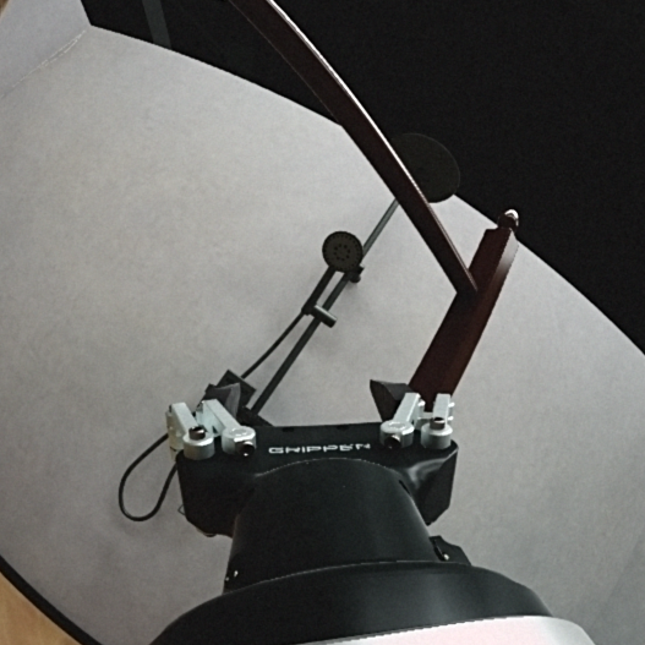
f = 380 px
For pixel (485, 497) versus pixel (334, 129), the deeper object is pixel (334, 129).
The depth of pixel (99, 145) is 125.3 centimeters.
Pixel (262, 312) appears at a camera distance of 118.4 centimeters.
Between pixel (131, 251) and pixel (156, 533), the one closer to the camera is pixel (156, 533).
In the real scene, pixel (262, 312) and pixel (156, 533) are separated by 78.7 centimeters, point to point.
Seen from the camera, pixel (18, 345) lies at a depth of 105.0 centimeters.
